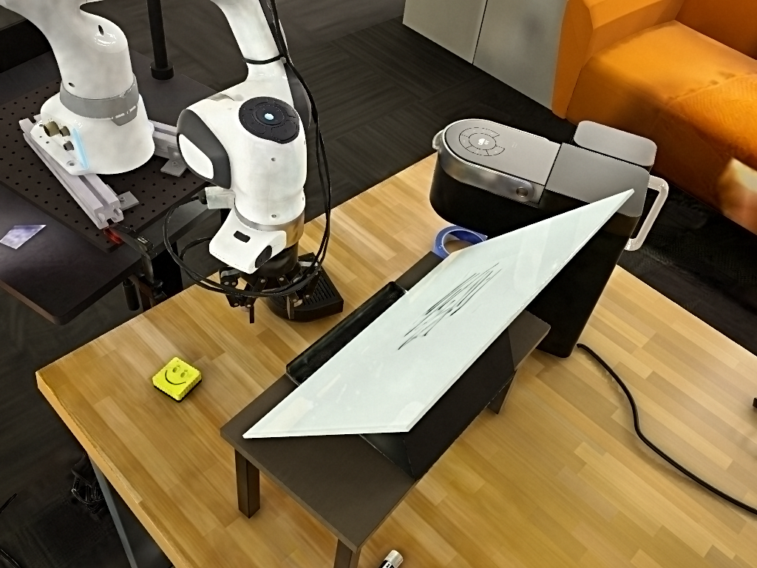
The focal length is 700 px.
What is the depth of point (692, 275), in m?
2.420
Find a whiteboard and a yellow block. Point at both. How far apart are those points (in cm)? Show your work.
Whiteboard: at (434, 337), depth ≈ 67.8 cm
Yellow block: at (175, 375), depth ≈ 101.8 cm
Offset in the image plane ≈ 35.8 cm
Depth offset = 101.8 − 67.8 = 34.0 cm
Total distance = √(offset in the image plane² + depth offset²) = √(35.8² + 34.0²) = 49.4 cm
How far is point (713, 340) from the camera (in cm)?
120.9
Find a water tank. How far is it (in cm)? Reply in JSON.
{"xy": [663, 189], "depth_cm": 104.4}
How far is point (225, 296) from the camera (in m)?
1.157
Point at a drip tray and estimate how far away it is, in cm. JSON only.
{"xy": [280, 310], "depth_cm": 112.4}
